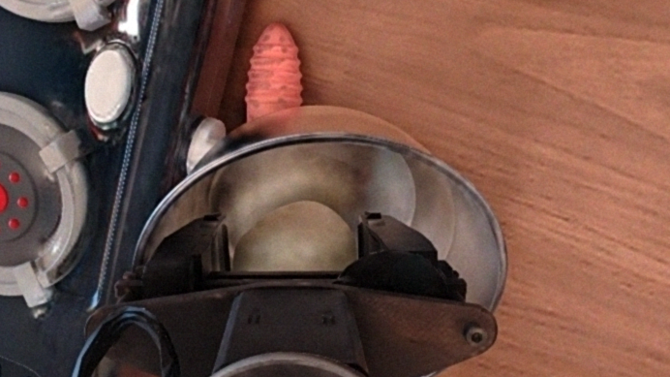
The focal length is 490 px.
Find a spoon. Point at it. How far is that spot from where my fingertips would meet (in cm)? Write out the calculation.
Where the fingertips would meet: at (294, 245), depth ≈ 18.6 cm
Spoon: at (271, 78), depth ≈ 19.6 cm
Forward = object depth − fingertip depth = 19.6 − 18.6 = 1.0 cm
Right of the fingertips ≈ -0.9 cm
Down from the fingertips ≈ -6.5 cm
Straight-line distance = √(forward² + right² + down²) = √(1.0² + (-0.9)² + (-6.5)²) = 6.6 cm
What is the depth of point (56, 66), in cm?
18.5
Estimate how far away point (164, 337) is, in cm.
9.2
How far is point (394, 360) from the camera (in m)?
0.123
